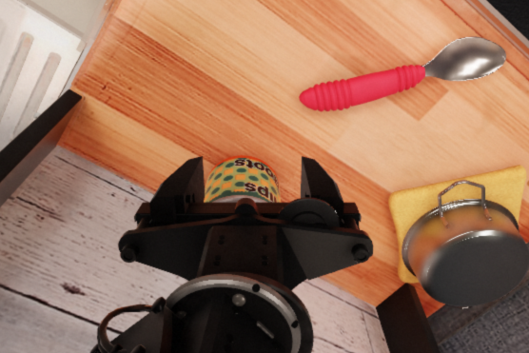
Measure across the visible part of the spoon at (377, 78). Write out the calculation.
True span ≈ 14.7 cm
Edge pixels: (298, 97), (504, 50)
Apparent span = √((504 - 298)² + (97 - 50)²) = 211 px
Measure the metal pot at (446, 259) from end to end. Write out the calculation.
True span ≈ 9.7 cm
Edge pixels: (425, 292), (507, 209)
Apparent span = √((507 - 425)² + (292 - 209)²) = 117 px
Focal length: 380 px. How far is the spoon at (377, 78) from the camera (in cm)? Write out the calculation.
Distance from the camera = focal length · true span / apparent span = 380 · 14.7 / 211 = 26.5 cm
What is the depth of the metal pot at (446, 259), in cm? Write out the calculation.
Distance from the camera = focal length · true span / apparent span = 380 · 9.7 / 117 = 31.5 cm
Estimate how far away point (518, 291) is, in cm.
35.4
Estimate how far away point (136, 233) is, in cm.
15.4
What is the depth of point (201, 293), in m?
0.105
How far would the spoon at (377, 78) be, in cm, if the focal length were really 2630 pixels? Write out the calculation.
Distance from the camera = focal length · true span / apparent span = 2630 · 14.7 / 211 = 183.2 cm
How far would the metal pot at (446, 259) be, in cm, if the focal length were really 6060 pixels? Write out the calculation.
Distance from the camera = focal length · true span / apparent span = 6060 · 9.7 / 117 = 502.4 cm
